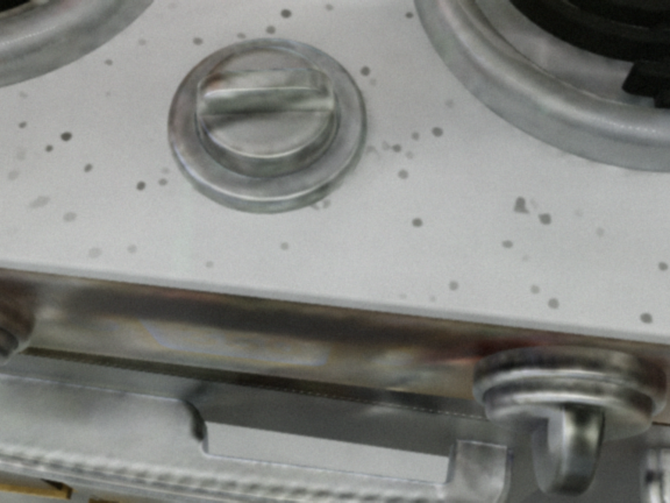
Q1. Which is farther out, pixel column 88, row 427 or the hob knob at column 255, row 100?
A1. pixel column 88, row 427

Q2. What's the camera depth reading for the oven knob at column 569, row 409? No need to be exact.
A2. approximately 0.24 m

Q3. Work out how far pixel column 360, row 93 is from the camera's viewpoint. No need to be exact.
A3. approximately 0.23 m

